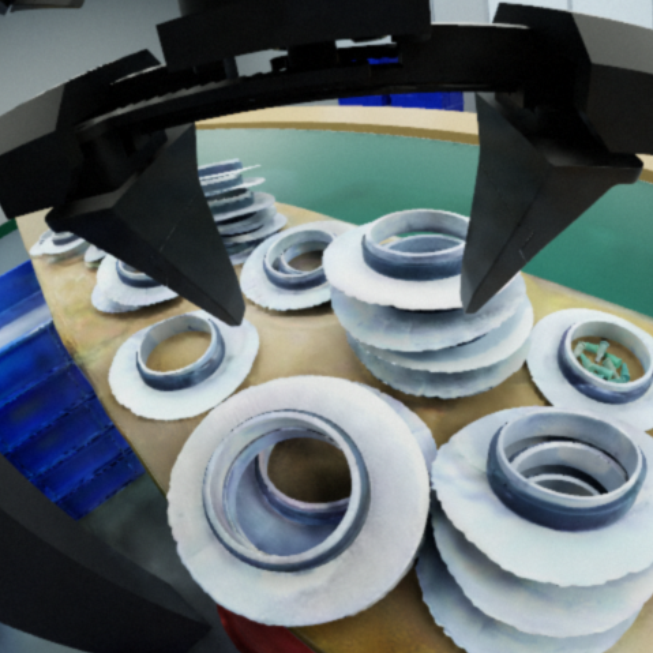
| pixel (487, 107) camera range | 0.094 m |
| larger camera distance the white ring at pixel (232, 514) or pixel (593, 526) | the white ring at pixel (232, 514) |
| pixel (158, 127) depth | 0.087 m |
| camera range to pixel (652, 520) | 0.091 m |
